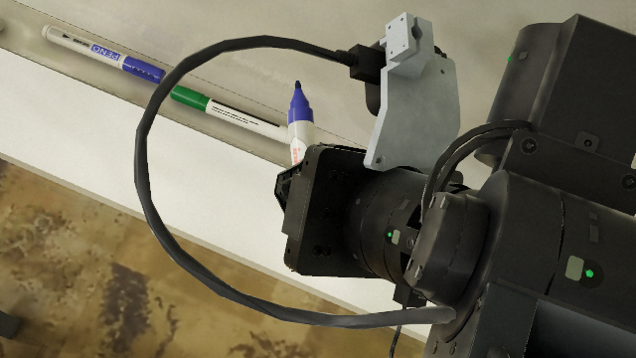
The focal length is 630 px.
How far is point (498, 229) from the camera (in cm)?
17.5
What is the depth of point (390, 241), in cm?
29.0
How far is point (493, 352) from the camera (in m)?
0.163
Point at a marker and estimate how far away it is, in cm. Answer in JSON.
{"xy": [50, 31], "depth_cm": 65.5}
